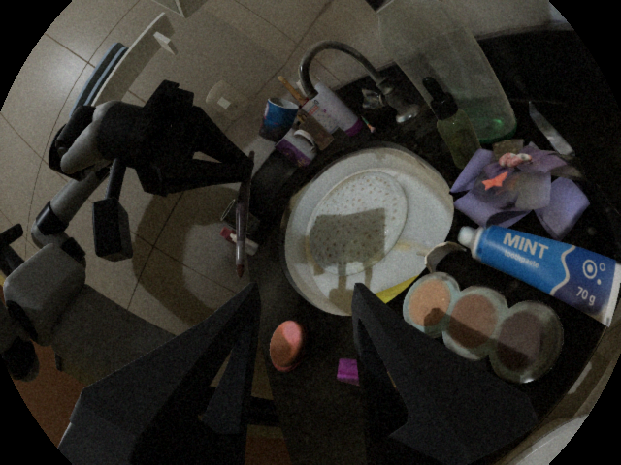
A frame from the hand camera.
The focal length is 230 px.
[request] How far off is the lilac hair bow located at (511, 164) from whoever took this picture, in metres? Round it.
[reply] Around 0.12 m.
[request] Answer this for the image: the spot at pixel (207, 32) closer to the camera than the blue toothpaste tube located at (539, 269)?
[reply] No.
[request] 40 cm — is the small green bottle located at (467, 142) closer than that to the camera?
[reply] Yes.
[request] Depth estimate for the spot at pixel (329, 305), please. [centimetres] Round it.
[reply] Close to 32 cm.
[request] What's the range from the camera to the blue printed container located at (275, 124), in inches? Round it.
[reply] That's 20 in.
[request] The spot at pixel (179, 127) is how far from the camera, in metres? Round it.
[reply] 0.15 m or so.
